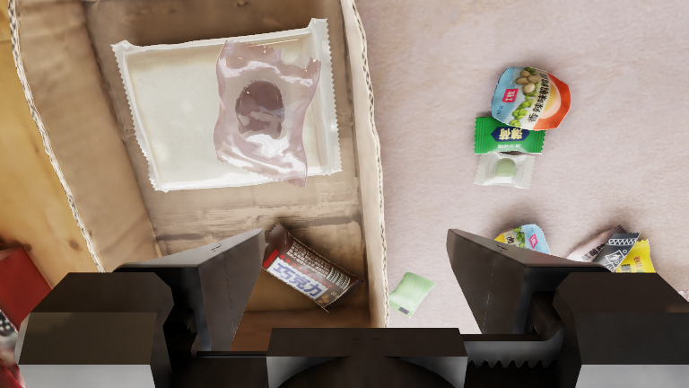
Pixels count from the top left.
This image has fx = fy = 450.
The distance between the lens and the light green candy near (405, 296) is 368 mm.
From the viewpoint of this photo, the brown chocolate bar near (283, 257) is 330 mm away.
Measured from the camera, the egg snack pack near (543, 94) is 281 mm away.
In this photo, of the transparent snack bag near (267, 127) and the black candy near (617, 245), the more distant one is the black candy.
Measured from the camera, the closer of the spot at pixel (383, 43) and the spot at pixel (411, 350) is the spot at pixel (411, 350).
From the lens, the spot at pixel (312, 231) is about 340 mm away.
Measured from the camera, the spot at pixel (581, 96) is 297 mm away.
In camera coordinates, the spot at pixel (666, 191) has a depth of 327 mm.
